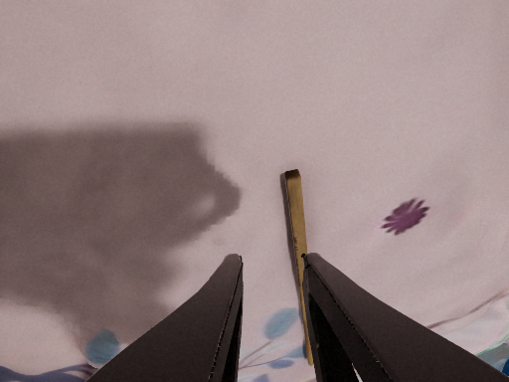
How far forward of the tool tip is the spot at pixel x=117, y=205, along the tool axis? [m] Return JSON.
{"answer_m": 0.04}
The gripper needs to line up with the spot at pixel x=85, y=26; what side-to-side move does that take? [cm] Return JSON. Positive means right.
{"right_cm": -6}
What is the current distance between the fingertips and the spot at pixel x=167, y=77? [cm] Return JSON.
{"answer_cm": 7}
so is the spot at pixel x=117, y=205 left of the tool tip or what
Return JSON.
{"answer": true}
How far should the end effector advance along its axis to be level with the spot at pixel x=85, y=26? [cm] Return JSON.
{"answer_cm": 2}
